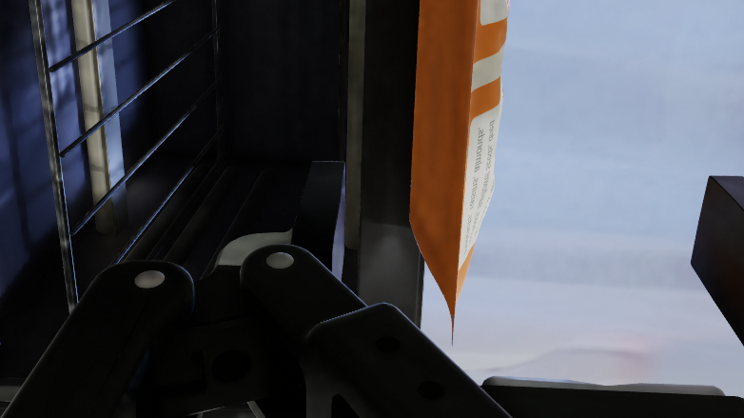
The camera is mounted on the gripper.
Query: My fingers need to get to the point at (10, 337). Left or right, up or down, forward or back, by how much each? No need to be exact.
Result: Roughly 0.17 meters left, 0.11 meters down and 0.09 meters forward.
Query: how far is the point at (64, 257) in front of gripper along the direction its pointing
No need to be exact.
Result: Roughly 0.07 meters.
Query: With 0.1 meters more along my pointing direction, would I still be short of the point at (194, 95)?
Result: Yes.
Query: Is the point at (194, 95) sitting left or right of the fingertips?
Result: Left, that's it.
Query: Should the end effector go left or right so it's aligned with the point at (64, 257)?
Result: Looks like left.
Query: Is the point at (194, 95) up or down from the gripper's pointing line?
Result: To aim directly at the point at (194, 95), the end effector must shift, in its own frame, down.
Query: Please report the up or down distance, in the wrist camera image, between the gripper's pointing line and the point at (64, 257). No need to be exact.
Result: I'd say 0.06 meters down.
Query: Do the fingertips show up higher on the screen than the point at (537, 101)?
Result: No.
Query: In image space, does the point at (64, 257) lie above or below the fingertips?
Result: The point at (64, 257) appears below the fingertips in the picture.
